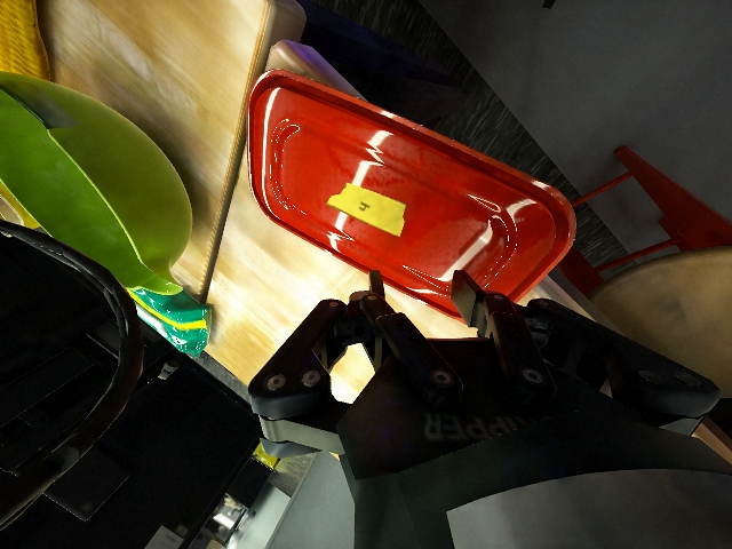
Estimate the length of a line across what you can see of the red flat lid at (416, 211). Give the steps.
Actual size ~ 24.1 cm
Opposite edges: (246, 131), (547, 273)
Size in the image = sqrt((547 - 246)**2 + (273 - 131)**2) = 333 px
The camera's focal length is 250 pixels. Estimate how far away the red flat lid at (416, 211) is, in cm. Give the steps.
Distance from the camera = focal length * actual size / size in the image = 250 * 24.1 / 333 = 18.1 cm
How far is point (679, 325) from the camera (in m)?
0.433
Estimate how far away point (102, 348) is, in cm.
103.9
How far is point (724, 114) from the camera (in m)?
0.689
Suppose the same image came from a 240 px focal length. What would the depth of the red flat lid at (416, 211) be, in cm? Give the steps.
Distance from the camera = focal length * actual size / size in the image = 240 * 24.1 / 333 = 17.4 cm
